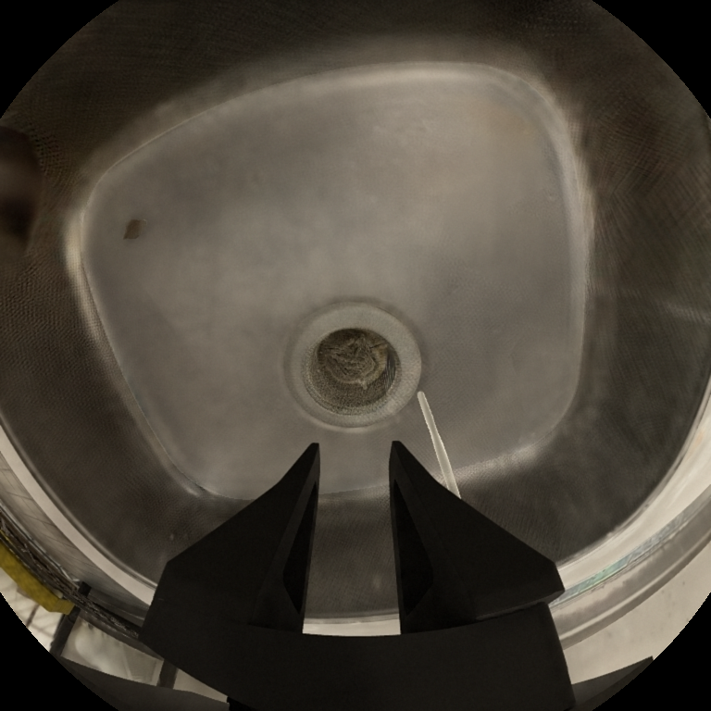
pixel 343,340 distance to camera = 202 millimetres
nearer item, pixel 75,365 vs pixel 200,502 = pixel 75,365
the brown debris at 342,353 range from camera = 201 millimetres
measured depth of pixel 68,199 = 119 millimetres
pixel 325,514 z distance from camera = 226 millimetres
